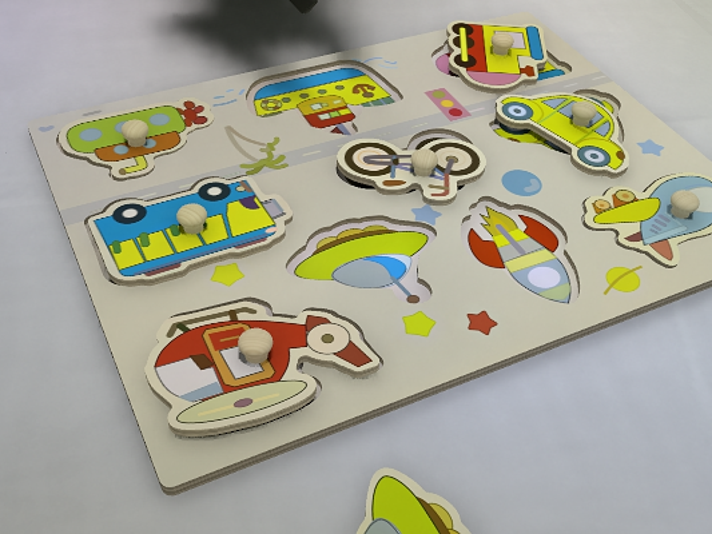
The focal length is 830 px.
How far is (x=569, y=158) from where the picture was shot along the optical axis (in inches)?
15.94

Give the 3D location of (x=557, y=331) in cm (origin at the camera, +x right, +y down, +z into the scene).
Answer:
(8.0, 2.6, 32.6)

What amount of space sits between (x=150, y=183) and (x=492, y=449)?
0.633 ft

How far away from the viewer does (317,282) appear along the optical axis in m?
0.338

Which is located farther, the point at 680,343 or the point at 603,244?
the point at 603,244

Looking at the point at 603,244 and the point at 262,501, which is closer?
the point at 262,501

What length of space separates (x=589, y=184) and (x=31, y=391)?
260 mm

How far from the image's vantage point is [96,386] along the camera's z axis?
303 millimetres

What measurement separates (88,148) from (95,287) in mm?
90

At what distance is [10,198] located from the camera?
0.372 meters

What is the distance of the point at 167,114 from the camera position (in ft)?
1.350

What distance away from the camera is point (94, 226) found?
352 millimetres

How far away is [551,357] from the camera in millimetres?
324

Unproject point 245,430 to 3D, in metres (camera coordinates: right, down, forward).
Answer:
(-0.038, 0.057, 0.287)

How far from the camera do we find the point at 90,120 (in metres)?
0.404

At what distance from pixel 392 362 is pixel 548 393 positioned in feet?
0.197

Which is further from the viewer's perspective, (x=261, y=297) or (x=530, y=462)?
(x=261, y=297)

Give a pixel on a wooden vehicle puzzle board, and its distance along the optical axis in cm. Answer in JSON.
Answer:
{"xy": [517, 230], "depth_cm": 37.1}
